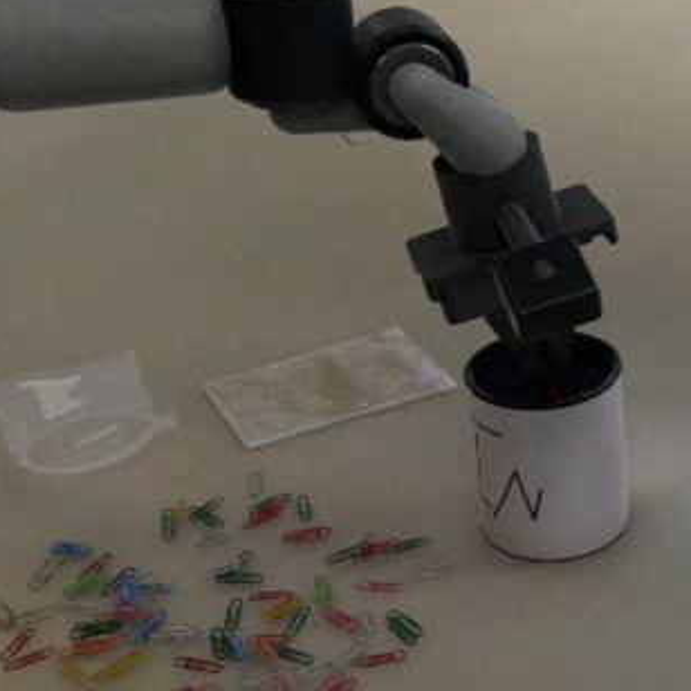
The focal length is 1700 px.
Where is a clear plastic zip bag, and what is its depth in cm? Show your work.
Position in the image: (395, 357)
Edges: (224, 416), (430, 355)
Size in pixels = sqrt((430 - 224)^2 + (416 - 355)^2) = 215 px
Real size: about 14.3 cm
Depth = focal length * real size / size in pixels = 1700 * 14.3 / 215 = 113.1 cm
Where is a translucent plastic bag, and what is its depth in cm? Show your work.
Position in the image: (61, 402)
Edges: (4, 435), (150, 398)
Size in pixels = sqrt((150 - 4)^2 + (435 - 398)^2) = 151 px
Real size: about 9.2 cm
Depth = focal length * real size / size in pixels = 1700 * 9.2 / 151 = 103.6 cm
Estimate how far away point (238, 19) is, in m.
0.802
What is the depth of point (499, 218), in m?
0.846
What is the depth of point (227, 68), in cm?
81.9
